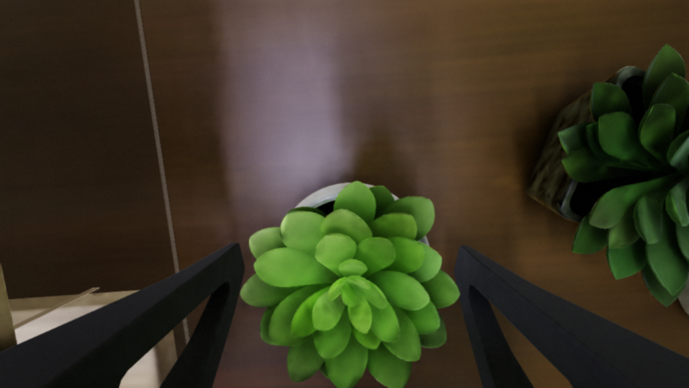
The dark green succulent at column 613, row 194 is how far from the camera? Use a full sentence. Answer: The estimated depth of the dark green succulent at column 613, row 194 from the camera is 3.6 inches.
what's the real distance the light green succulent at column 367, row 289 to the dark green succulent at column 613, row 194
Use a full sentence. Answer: Measured in 3D, the distance from the light green succulent at column 367, row 289 to the dark green succulent at column 613, row 194 is 3.1 inches.
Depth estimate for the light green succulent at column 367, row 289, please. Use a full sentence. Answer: The distance from the camera to the light green succulent at column 367, row 289 is 3.5 inches.
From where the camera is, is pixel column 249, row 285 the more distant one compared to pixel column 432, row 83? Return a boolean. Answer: False
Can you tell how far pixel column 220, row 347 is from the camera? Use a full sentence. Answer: The image puts pixel column 220, row 347 at a depth of 4.0 inches.
